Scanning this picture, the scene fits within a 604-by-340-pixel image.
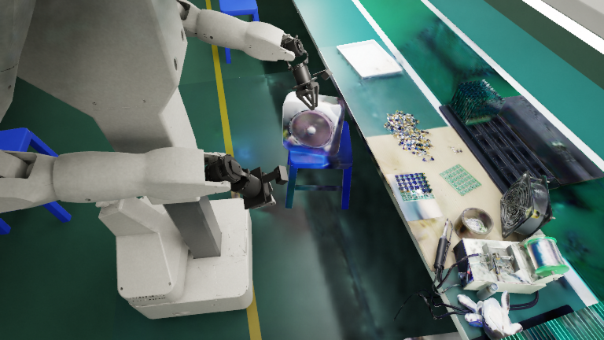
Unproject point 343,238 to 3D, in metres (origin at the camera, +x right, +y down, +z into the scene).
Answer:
(0.233, 0.388, 1.780)

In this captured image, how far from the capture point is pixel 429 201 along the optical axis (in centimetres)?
105.9

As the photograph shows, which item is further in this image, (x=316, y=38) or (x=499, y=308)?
(x=316, y=38)

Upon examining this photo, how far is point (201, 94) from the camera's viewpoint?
100.37 inches

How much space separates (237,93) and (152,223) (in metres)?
1.571

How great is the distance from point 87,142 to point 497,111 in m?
2.450

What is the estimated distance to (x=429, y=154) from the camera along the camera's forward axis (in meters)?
1.192

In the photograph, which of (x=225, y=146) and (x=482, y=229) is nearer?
(x=482, y=229)

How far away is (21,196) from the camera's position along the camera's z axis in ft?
1.893

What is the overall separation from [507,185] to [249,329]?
4.078 ft

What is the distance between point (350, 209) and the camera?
190.1cm

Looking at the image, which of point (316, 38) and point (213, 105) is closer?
point (316, 38)

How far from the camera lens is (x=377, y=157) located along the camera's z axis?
1181mm

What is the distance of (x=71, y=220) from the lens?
1.809 m

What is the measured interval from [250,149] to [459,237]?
151.9 cm

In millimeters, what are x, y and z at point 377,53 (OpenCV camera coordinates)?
(386, -601, 1622)

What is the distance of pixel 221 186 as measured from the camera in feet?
2.318
